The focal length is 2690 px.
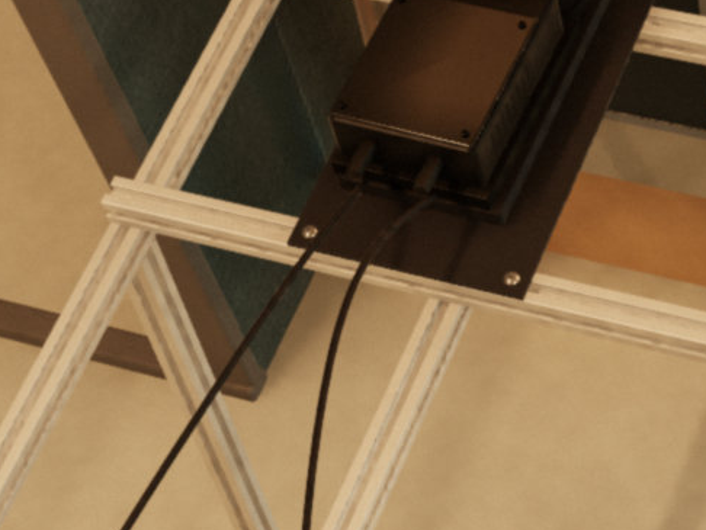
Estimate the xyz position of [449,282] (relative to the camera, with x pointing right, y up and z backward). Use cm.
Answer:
(5.2, -0.9, -145.7)

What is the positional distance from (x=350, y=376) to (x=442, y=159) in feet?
2.636

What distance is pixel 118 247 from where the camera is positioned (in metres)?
1.550

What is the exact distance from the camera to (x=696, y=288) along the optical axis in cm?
222.2

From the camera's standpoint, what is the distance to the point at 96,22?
190.9cm

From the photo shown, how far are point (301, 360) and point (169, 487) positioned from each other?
0.155 m

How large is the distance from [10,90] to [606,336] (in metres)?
1.164

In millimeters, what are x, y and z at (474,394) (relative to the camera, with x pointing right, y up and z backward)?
(99, -106, -2203)

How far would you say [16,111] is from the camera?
97.50 inches

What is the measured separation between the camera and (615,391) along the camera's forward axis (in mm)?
2178

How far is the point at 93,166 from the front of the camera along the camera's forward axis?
7.942 feet

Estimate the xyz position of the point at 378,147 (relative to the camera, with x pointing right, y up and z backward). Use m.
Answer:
(0.014, 0.064, -1.466)

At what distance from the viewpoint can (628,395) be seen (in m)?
2.174

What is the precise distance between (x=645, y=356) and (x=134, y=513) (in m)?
0.935

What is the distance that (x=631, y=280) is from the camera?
2.238m

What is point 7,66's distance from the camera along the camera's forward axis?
2.511 metres

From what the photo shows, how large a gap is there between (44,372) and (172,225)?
0.366 feet

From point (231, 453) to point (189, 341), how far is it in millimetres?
133
